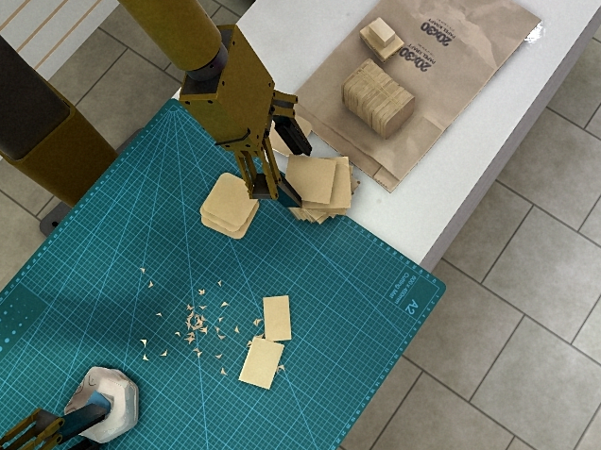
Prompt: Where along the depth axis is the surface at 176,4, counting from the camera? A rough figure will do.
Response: 50 centimetres

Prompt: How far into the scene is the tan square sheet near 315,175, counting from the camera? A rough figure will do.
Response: 79 centimetres

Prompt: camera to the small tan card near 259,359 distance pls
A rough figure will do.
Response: 77 centimetres

